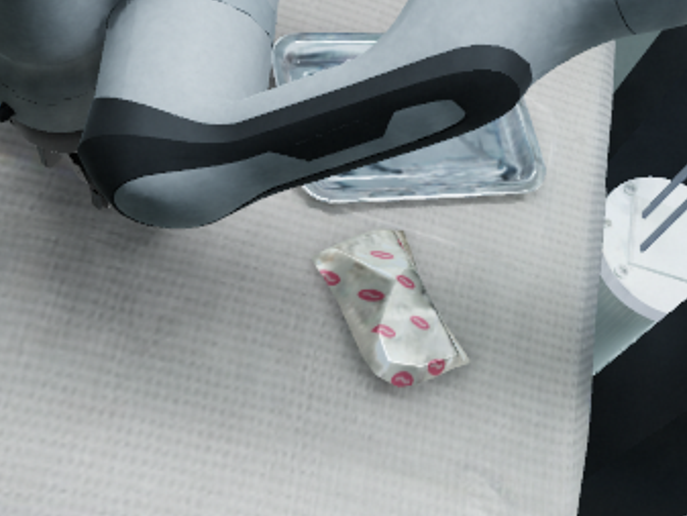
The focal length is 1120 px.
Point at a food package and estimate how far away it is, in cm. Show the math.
Pixel: (386, 335)
Endpoints: (350, 330), (426, 291)
Apparent span = √((426 − 350)² + (330 − 291)²) = 85 px
Real span ≈ 7.4 cm
Depth = focal length × real span ÷ apparent span = 1120 × 7.4 ÷ 85 = 97.5 cm
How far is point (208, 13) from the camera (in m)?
0.614
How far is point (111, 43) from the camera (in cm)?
62.1
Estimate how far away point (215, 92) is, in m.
0.601
